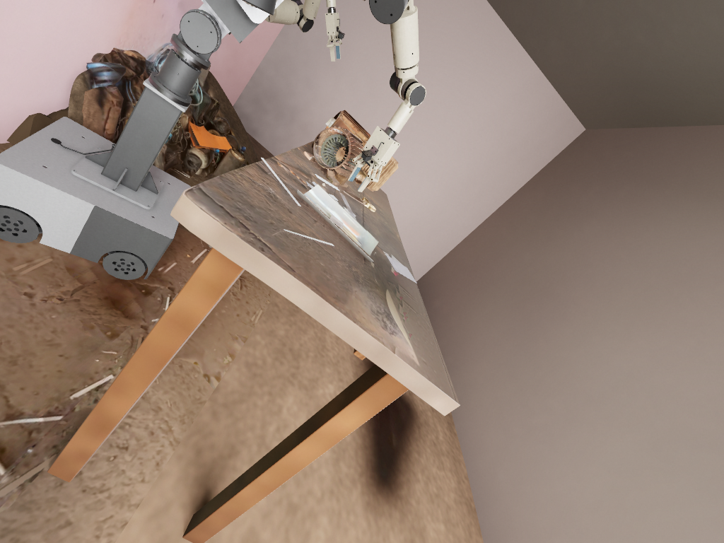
[INFO] nearer item, the spot at pixel (x=45, y=166) vs the curled sheet at (x=334, y=209): The curled sheet at (x=334, y=209).
[INFO] sensor-to-spot at pixel (x=445, y=498) distance: 1.7 m.
[INFO] distance from camera to the brown motor housing at (x=353, y=146): 1.1 m.
[INFO] range the spot at pixel (x=583, y=430) to the spot at pixel (x=684, y=445): 0.4 m.
[INFO] the spot at pixel (x=684, y=445) vs the spot at pixel (x=583, y=430) farther: The spot at pixel (x=583, y=430).
[INFO] viewer distance to the spot at pixel (x=620, y=411): 1.6 m.
